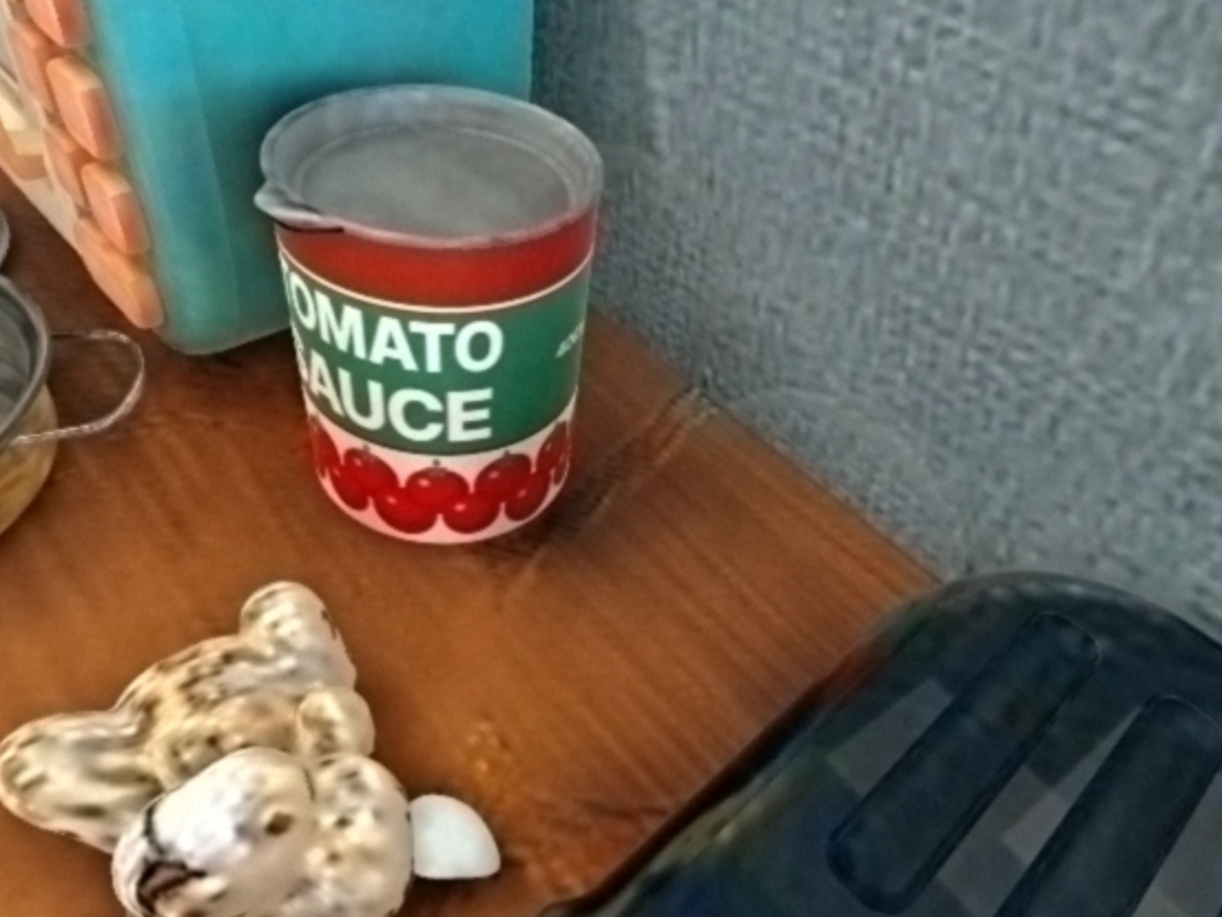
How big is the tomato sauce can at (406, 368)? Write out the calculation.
Real size ≈ 10.1 cm
Endpoints: (386, 533), (442, 84)
Size in pixels = √((442 − 386)² + (533 − 84)²) = 452 px
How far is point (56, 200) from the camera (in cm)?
24.7
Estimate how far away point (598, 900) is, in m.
0.128
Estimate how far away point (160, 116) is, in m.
0.176
